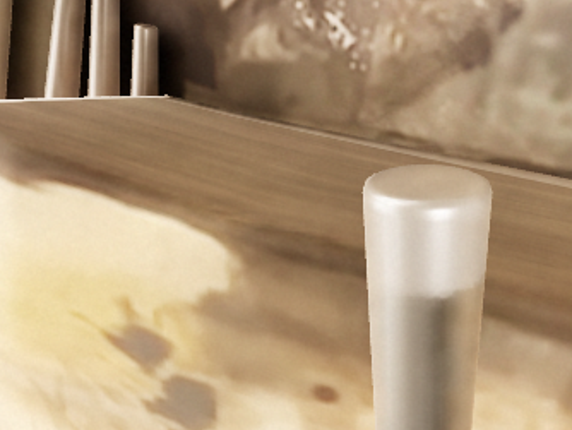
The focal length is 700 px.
Relative to the camera, pixel (410, 372) sits at a depth of 100 mm.
Looking through the camera, pixel (555, 199) is about 250 mm away.
The real-world distance between pixel (254, 262) and pixel (327, 355) is approximately 33 mm.
Taking depth into account, pixel (555, 199) and pixel (117, 158) are 154 mm apart.
The Euclidean distance from pixel (410, 372) to pixel (324, 398) measures 100 mm.
